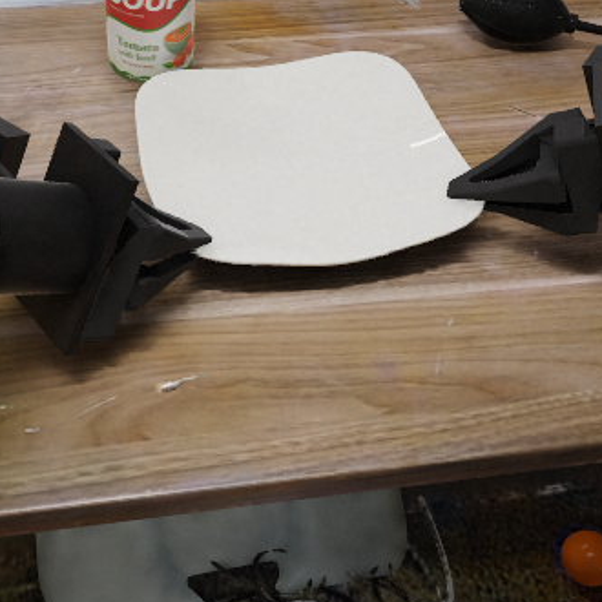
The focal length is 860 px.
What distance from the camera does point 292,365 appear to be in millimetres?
489

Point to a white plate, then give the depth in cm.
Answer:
(232, 139), 59.9 cm

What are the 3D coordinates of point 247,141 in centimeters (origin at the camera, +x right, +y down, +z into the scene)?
(-3.8, -11.3, 59.9)

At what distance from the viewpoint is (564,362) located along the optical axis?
51.3 cm

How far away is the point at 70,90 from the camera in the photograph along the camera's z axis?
628 mm

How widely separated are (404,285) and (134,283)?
6.94 inches

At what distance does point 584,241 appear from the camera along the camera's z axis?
58.0 centimetres

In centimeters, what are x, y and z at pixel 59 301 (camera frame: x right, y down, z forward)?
(-12.5, 0.0, 43.9)

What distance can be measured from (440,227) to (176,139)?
19.2 centimetres

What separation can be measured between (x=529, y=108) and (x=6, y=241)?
0.440 meters

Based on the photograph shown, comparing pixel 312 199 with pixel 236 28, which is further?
pixel 236 28

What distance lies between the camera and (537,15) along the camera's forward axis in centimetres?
68.7

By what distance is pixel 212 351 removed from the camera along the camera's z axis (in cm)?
48.9

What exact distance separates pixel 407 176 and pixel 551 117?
99 millimetres

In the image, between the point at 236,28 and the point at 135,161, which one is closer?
the point at 135,161

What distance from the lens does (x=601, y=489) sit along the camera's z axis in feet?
4.842

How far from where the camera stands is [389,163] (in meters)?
0.592
